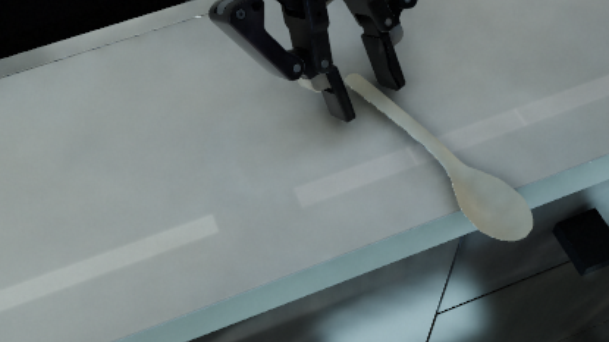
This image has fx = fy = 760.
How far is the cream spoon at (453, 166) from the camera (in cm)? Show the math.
True size: about 13.8 cm
Opposite edges: (366, 79), (524, 237)
Size in the image = sqrt((524 - 366)^2 + (237 - 79)^2) = 223 px
Distance from the camera = focal length * true size / size in the image = 760 * 13.8 / 223 = 47.0 cm
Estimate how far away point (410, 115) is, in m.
0.476
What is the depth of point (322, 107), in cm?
48.3
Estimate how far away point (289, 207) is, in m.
0.444
